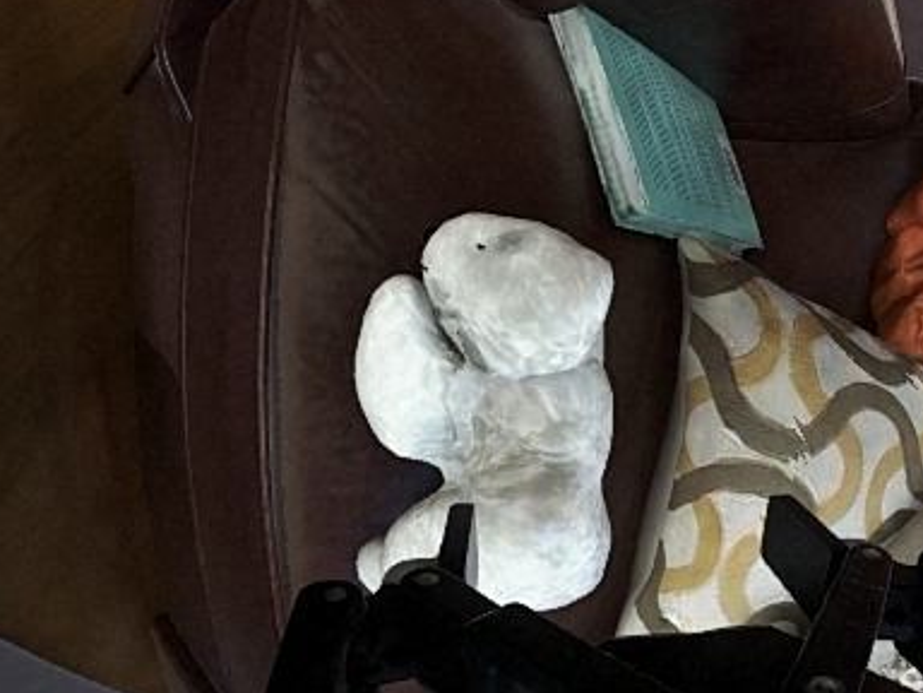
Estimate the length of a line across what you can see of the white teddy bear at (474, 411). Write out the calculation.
Actual span ≈ 9.3 cm
Edges: (365, 411), (612, 411)
Span in pixels = 612 - 365 = 247 px
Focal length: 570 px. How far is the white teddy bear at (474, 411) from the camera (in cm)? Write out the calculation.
Depth = focal length * actual span / span in pixels = 570 * 9.3 / 247 = 21.5 cm
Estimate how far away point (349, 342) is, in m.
0.234
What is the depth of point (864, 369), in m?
0.386
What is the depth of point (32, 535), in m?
0.454
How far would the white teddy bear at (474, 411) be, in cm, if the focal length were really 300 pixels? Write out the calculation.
Depth = focal length * actual span / span in pixels = 300 * 9.3 / 247 = 11.3 cm
